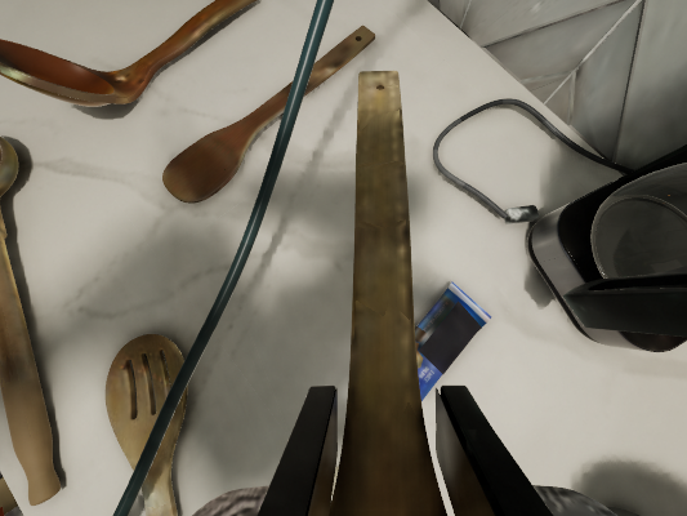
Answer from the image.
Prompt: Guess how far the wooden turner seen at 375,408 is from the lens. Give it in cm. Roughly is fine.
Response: 7 cm

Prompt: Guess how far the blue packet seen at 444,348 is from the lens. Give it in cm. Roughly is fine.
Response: 21 cm

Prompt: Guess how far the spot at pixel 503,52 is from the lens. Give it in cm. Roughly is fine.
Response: 28 cm

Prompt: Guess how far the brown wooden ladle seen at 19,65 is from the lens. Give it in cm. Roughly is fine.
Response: 26 cm

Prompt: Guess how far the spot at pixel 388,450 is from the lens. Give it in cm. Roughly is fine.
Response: 6 cm

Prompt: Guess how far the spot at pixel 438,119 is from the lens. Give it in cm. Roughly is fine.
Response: 28 cm

